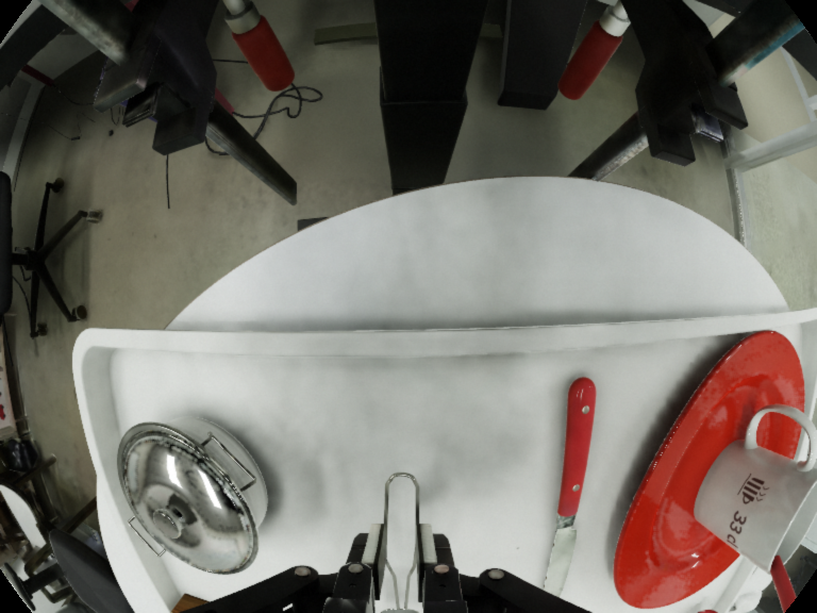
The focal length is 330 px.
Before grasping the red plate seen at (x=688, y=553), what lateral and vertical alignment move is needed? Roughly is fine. Translate 26cm to the right and 11cm down.
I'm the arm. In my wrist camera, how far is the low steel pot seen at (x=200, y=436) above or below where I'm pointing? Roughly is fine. That's 4cm up, gripper frame.
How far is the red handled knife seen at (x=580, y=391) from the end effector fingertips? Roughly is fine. 12cm away.
